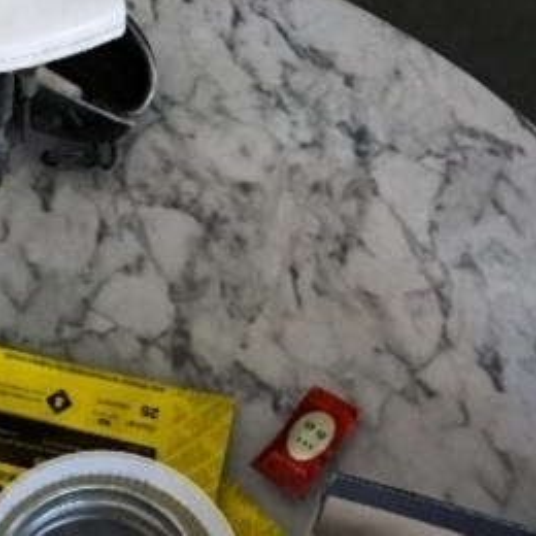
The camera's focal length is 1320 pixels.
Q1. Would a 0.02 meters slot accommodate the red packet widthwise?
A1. no

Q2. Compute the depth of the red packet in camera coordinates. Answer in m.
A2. about 0.74 meters

